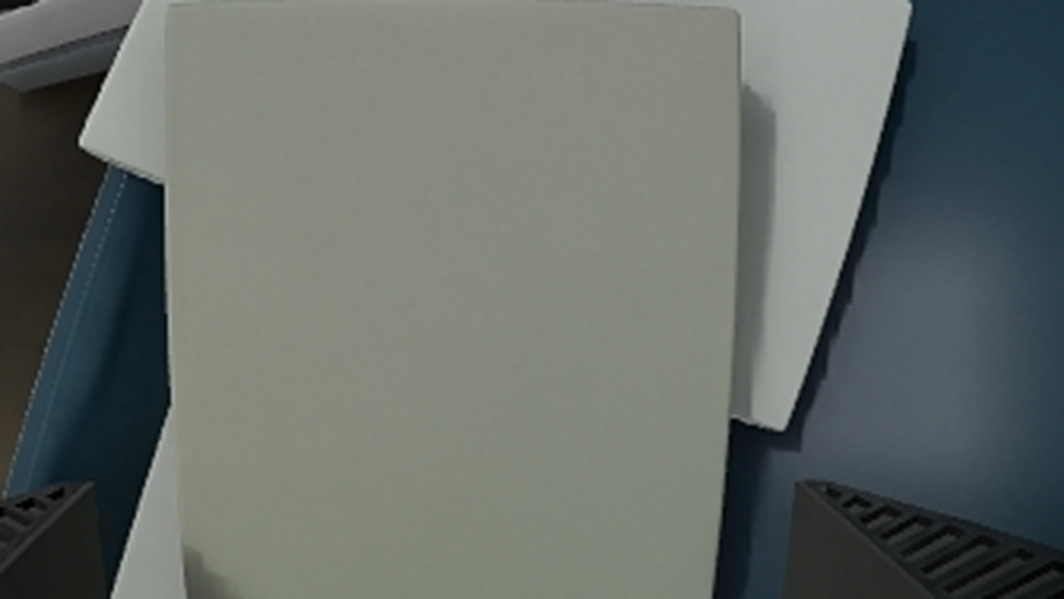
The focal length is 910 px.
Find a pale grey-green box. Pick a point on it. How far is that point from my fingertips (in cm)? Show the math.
Where the fingertips would meet: at (444, 538), depth ≈ 13.1 cm
Pale grey-green box: at (410, 255), depth ≈ 11.6 cm
Forward = object depth - fingertip depth = 11.6 - 13.1 = -1.5 cm
Right of the fingertips ≈ -0.5 cm
Down from the fingertips ≈ -4.2 cm
Total distance = sqrt(forward^2 + right^2 + down^2) = sqrt((-1.5)^2 + (-0.5)^2 + (-4.2)^2) = 4.5 cm
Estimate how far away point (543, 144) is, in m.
0.115
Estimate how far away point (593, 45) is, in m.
0.113
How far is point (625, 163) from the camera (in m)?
0.115
